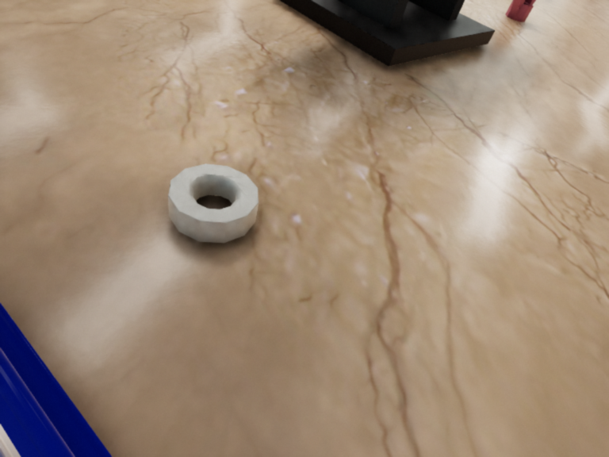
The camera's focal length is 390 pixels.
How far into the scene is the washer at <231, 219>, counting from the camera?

around 126 millimeters

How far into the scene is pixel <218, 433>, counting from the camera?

around 92 millimeters

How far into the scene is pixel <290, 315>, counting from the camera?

around 119 millimeters

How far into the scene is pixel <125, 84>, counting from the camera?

around 187 millimeters

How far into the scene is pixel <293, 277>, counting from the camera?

around 129 millimeters

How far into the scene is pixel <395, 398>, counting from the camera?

around 108 millimeters

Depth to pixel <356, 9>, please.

around 304 millimeters

